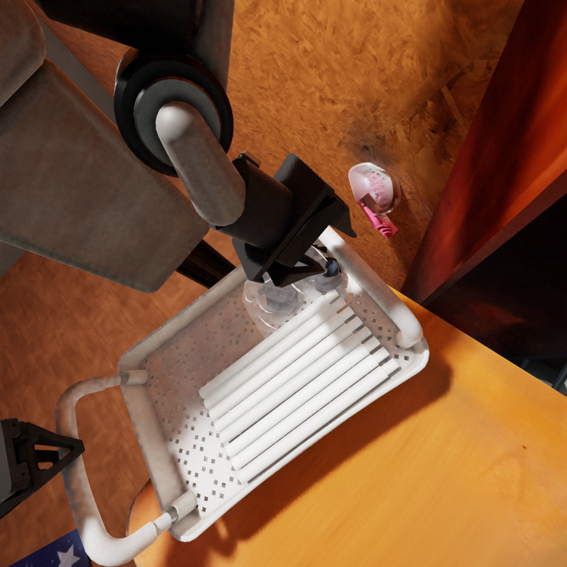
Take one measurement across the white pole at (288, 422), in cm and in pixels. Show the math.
Real size ≈ 26.4 cm
Edge pixels: (232, 465), (386, 350)
Size in pixels = √((386 - 232)² + (465 - 350)²) = 192 px
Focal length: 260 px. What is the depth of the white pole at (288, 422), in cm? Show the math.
Depth = focal length · real size / size in pixels = 260 · 26.4 / 192 = 35.8 cm
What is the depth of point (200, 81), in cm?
12.6
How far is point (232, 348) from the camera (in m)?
0.431
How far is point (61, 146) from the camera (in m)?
0.250
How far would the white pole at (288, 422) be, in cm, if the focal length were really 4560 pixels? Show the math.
Depth = focal length · real size / size in pixels = 4560 · 26.4 / 192 = 627.0 cm
